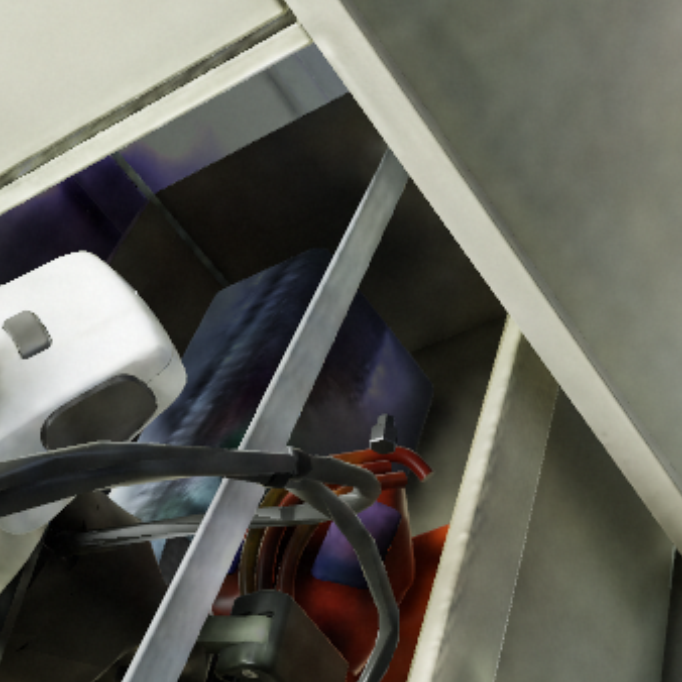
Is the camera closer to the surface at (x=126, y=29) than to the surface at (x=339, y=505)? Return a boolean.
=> false
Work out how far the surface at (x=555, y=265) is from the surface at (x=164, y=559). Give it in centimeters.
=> 21.3
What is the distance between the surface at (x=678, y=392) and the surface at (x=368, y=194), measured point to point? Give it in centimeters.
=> 14.1
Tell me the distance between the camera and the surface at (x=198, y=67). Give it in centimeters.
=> 43.3
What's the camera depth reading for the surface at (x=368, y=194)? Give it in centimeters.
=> 45.8
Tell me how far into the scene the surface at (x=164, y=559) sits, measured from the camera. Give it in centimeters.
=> 56.6
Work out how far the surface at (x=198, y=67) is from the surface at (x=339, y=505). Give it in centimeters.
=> 18.3
